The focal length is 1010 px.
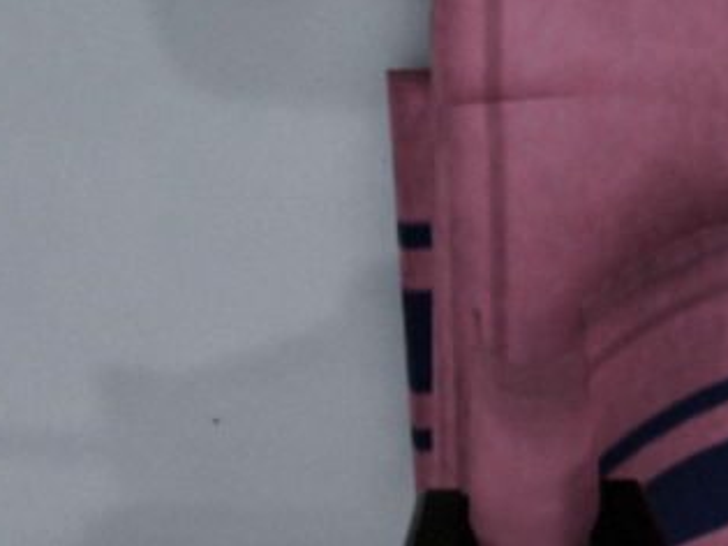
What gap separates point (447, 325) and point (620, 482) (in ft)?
0.132

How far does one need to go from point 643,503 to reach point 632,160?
0.050 metres

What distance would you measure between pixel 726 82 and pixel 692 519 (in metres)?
0.064

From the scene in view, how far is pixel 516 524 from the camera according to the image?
0.096 meters

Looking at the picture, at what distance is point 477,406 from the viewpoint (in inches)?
3.97

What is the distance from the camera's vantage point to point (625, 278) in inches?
4.35

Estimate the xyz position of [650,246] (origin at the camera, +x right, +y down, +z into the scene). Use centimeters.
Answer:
(4.1, -0.4, 13.9)

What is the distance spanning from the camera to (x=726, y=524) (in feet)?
0.491

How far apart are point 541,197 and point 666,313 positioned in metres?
0.025

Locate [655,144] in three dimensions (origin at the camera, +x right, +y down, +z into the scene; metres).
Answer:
(0.039, -0.017, 0.132)

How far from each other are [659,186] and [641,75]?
1.6 centimetres

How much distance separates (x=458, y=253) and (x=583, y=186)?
1.9cm

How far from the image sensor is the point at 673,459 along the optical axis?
134 mm

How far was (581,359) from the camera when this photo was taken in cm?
9.9

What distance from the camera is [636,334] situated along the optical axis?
0.115m

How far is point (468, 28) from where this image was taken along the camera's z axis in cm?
13.0

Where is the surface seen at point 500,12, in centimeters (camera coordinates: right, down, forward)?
(1.8, -3.4, 12.9)

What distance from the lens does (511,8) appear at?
0.422 feet
